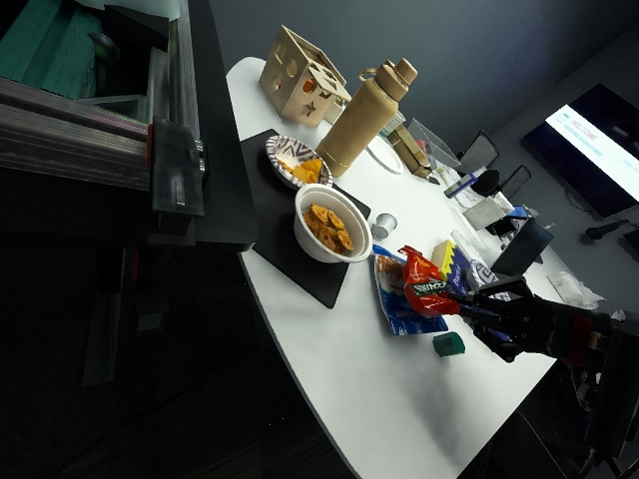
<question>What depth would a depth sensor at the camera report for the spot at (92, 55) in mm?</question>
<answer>184 mm.</answer>
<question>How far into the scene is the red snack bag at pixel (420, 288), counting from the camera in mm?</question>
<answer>369 mm.</answer>
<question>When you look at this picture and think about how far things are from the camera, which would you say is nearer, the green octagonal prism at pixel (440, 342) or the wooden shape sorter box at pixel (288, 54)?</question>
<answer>The green octagonal prism.</answer>
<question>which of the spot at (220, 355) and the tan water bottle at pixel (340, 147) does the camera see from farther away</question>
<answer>The spot at (220, 355).</answer>
